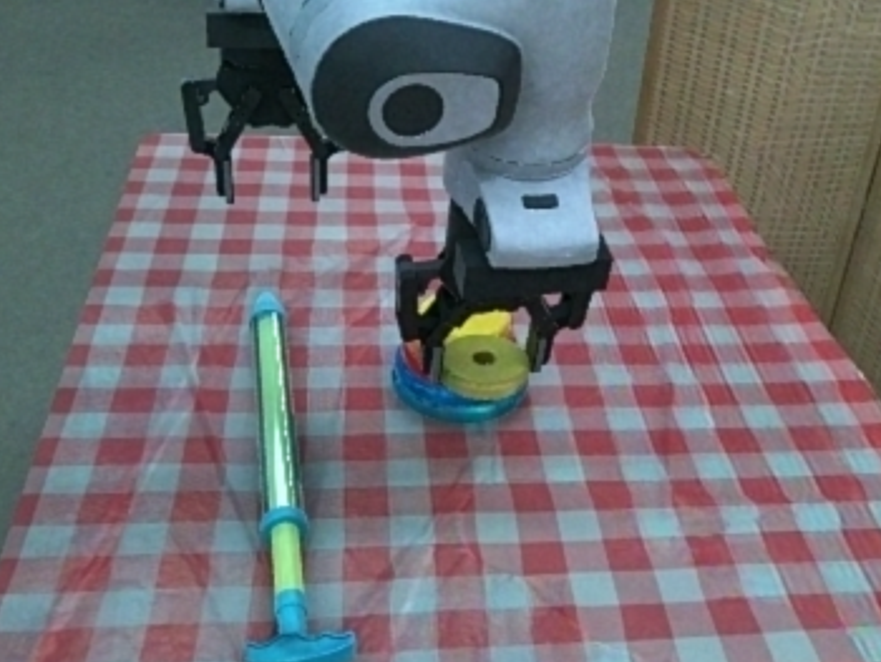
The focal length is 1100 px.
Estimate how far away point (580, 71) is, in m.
0.607
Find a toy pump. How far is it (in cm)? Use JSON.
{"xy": [288, 529], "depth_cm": 75.4}
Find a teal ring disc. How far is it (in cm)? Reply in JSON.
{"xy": [492, 406], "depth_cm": 91.1}
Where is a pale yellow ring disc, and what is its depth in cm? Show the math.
Pixel: (494, 368)
Edges: (443, 367), (530, 367)
Span in pixels = 530 - 443 = 87 px
Real span ≈ 6.2 cm
Depth = focal length * real span / span in pixels = 1100 * 6.2 / 87 = 78.4 cm
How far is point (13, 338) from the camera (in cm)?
210.8
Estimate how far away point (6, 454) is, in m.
1.836
